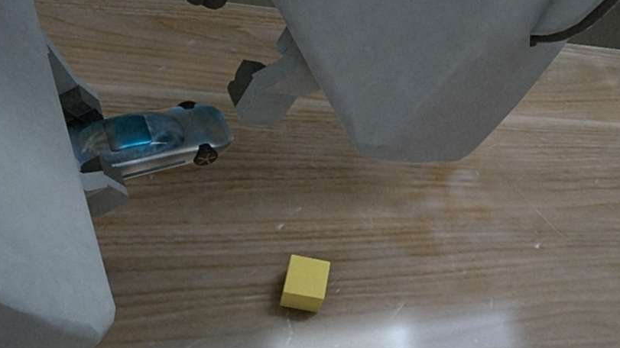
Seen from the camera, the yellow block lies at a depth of 30.8 cm.
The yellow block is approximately 2.5 cm in width.
